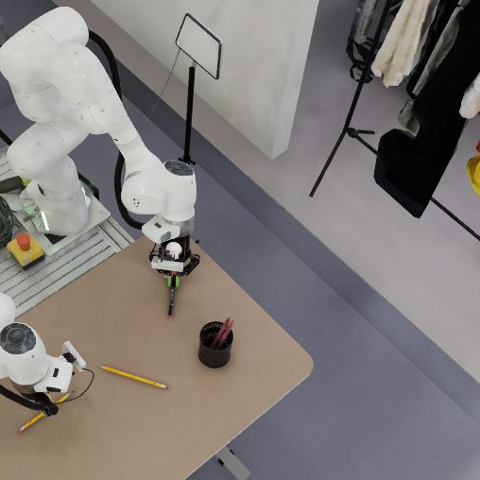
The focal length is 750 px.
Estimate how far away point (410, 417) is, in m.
2.83
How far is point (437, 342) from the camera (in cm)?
299.7
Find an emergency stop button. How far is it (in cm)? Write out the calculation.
Pixel: (25, 249)
Opposite edges: (15, 261), (37, 242)
Span in the image = sqrt((37 - 15)^2 + (261 - 242)^2) = 29 px
Actual span ≈ 8.5 cm
Depth = focal length * actual span / span in the image = 750 * 8.5 / 29 = 219.8 cm
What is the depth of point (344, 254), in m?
3.18
